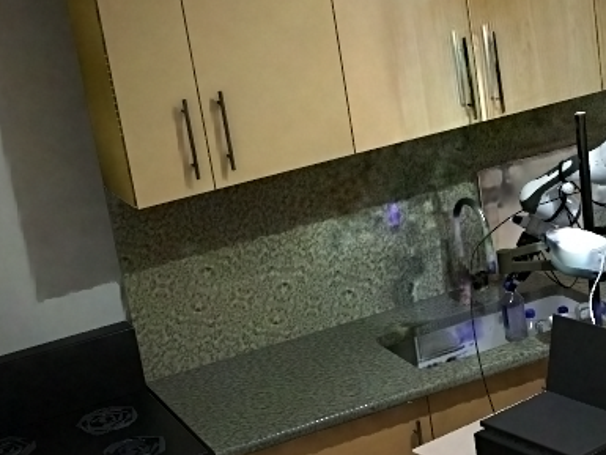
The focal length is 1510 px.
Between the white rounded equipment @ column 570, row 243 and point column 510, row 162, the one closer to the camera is the white rounded equipment @ column 570, row 243.
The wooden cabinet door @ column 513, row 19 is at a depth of 428 cm.
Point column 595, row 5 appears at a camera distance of 438 cm.
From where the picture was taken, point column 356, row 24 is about 409 cm away.
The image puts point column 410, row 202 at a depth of 461 cm.
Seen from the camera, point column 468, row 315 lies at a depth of 456 cm.
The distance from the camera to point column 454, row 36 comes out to 422 cm.
